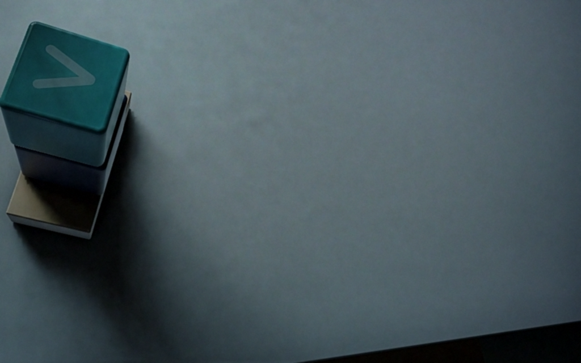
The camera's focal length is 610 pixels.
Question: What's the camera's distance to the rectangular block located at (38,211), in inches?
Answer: 8.5 inches

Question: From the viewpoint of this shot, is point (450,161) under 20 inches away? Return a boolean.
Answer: True

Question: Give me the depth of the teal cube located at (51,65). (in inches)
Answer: 6.8 inches

